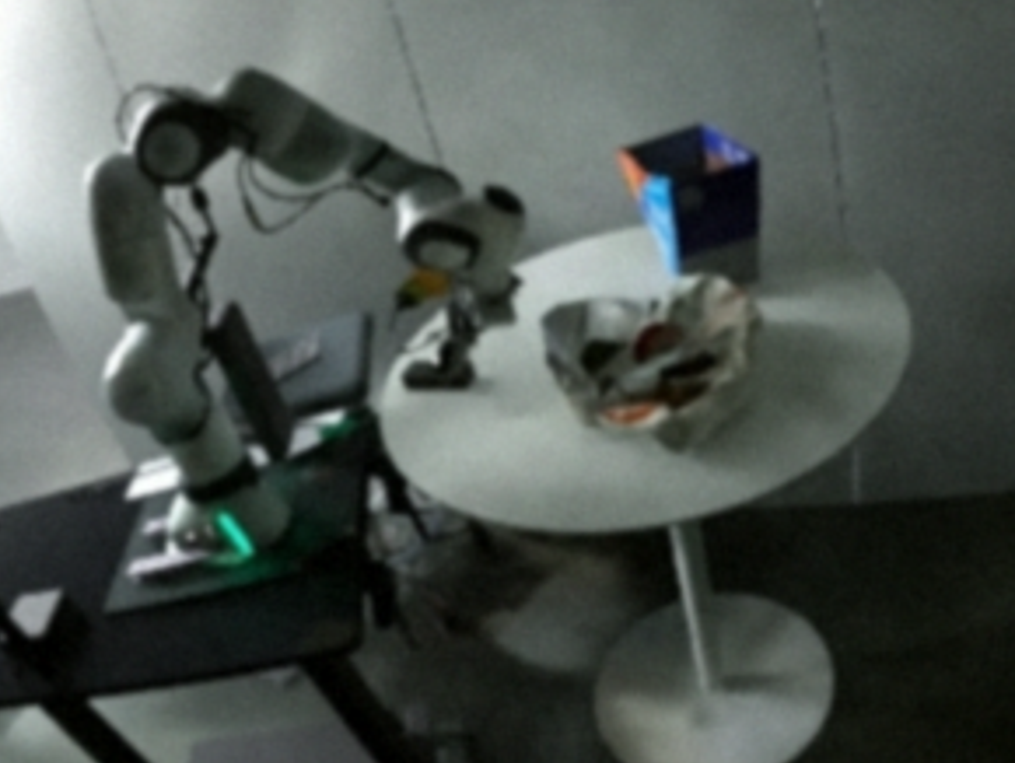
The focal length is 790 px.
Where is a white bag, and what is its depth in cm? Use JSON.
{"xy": [712, 306], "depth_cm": 118.8}
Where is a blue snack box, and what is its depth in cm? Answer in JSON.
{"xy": [715, 211], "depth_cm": 129.1}
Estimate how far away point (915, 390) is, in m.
1.964
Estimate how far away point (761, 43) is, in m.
1.619
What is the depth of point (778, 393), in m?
1.076
